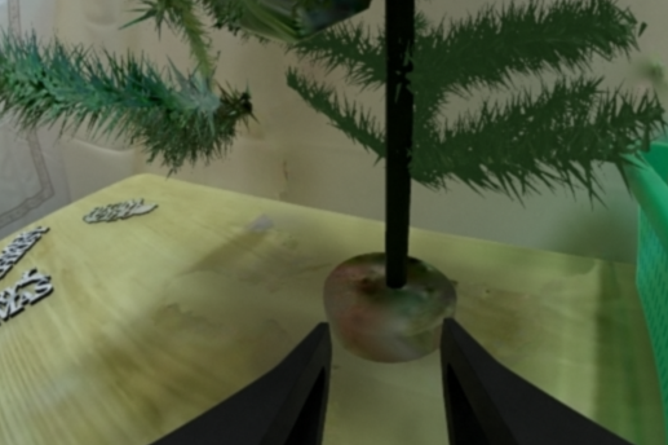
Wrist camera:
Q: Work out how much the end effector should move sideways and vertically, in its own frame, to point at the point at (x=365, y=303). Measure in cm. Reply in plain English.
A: Move the gripper 1.0 cm to the left and 3.1 cm down.
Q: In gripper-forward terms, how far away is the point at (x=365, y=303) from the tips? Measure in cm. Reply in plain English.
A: Still 5.4 cm.
